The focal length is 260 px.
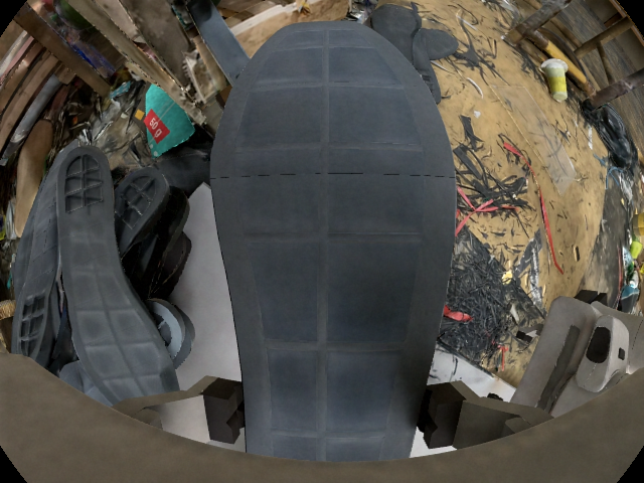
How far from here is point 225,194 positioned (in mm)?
85

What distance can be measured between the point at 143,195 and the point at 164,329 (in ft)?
0.457

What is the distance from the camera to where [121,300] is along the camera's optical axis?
0.610 feet

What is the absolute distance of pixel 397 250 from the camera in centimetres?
7.9

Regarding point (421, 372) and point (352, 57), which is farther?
point (352, 57)

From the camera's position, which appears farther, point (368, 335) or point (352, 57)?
point (352, 57)

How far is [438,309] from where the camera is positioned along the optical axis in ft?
0.245

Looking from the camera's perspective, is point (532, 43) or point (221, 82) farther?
point (532, 43)

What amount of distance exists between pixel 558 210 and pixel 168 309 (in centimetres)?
69.4

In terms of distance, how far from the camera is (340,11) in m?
0.283

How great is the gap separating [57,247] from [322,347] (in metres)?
0.286

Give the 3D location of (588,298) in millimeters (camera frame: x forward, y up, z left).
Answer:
(355, -125, -586)

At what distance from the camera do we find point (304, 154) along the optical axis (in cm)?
8.7

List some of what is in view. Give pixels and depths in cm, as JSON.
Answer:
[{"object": "teal packet", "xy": [163, 120], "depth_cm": 35.5}, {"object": "grey rubber sole", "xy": [297, 158], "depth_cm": 8.6}, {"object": "shoe sole", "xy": [100, 309], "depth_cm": 17.3}, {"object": "black plastic bag", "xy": [592, 117], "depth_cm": 40.9}]

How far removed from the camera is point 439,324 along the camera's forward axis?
0.074 meters

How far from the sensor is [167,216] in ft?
0.906

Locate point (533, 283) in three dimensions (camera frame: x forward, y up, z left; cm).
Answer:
(39.1, -8.1, -41.3)

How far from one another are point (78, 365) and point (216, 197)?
0.288 m
